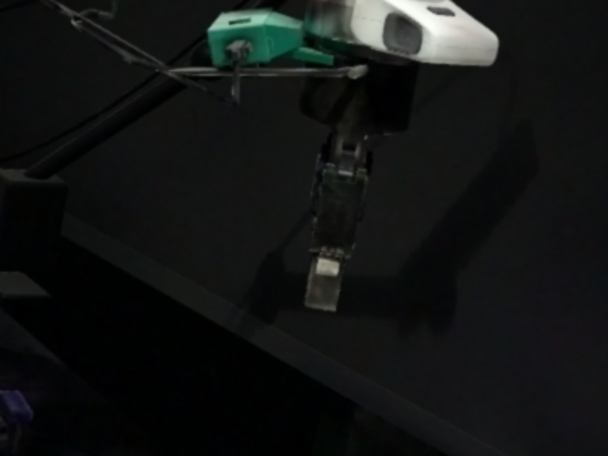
The distance between the lens and the spot at pixel x=42, y=409 is 1.45 m.
Along the camera's viewing axis, the spot at pixel x=49, y=225 is 2.00 m out.
Measured in 3D, the distance from the spot at pixel x=88, y=31 to the spot at pixel x=49, y=269 is 0.97 m.
